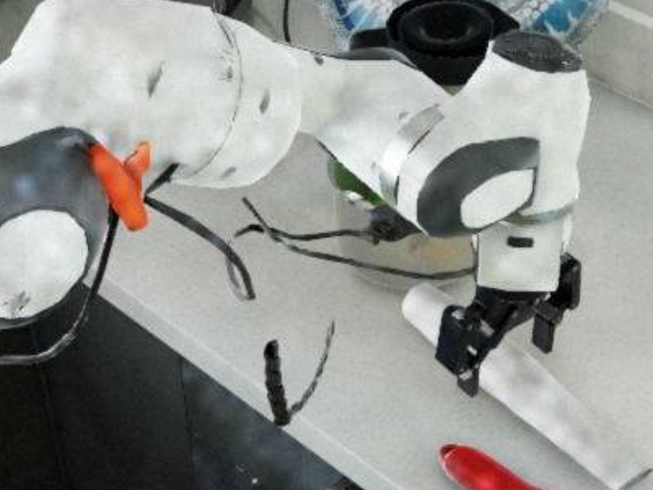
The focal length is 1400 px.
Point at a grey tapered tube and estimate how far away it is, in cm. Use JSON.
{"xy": [554, 402], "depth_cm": 124.0}
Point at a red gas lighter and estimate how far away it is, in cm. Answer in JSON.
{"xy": [476, 481], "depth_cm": 119.6}
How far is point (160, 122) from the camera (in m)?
0.814
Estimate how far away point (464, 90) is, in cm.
104.8
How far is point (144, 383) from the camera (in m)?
1.547
